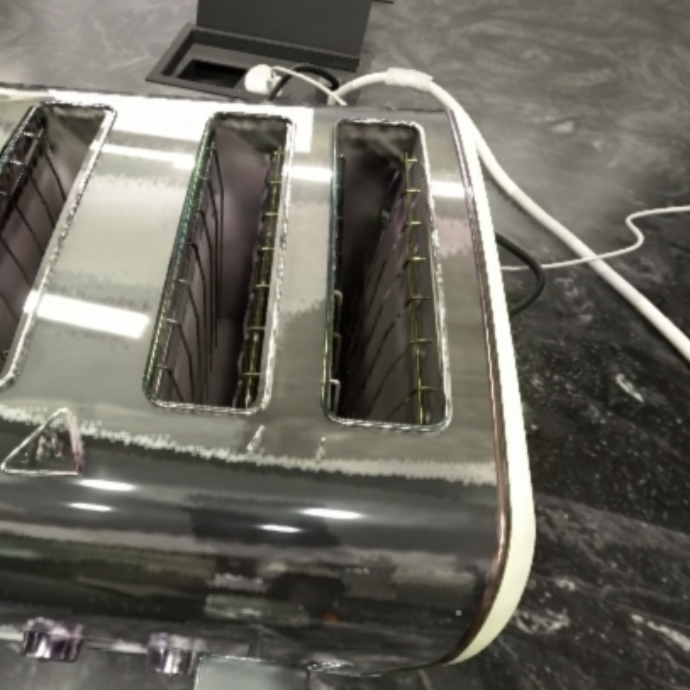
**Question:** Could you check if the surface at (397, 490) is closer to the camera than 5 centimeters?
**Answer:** No.

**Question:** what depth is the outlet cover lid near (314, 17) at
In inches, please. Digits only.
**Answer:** 23.8

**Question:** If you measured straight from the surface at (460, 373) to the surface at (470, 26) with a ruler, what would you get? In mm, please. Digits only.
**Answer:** 671

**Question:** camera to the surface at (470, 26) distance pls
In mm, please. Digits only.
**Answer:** 694

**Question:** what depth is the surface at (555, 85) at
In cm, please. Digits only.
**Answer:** 63.5

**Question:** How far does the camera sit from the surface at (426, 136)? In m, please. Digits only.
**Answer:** 0.214

